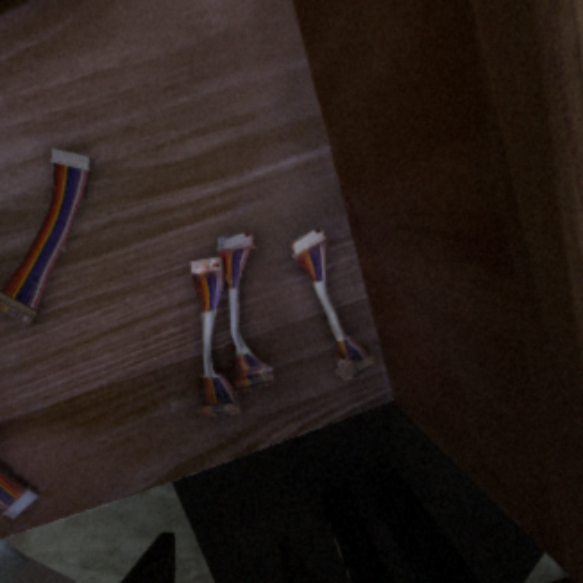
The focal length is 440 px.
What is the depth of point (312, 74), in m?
0.258
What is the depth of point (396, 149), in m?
0.181
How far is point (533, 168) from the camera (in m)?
0.108
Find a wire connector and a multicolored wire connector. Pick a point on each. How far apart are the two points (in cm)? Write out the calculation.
Wire connector: at (213, 272), depth ≈ 27.8 cm
Multicolored wire connector: at (15, 496), depth ≈ 29.9 cm
Offset across the image ≈ 20.2 cm
Depth offset = 29.9 - 27.8 = 2.1 cm
Total distance = sqrt(offset across the image^2 + depth offset^2) = sqrt(20.2^2 + 2.1^2) = 20.3 cm
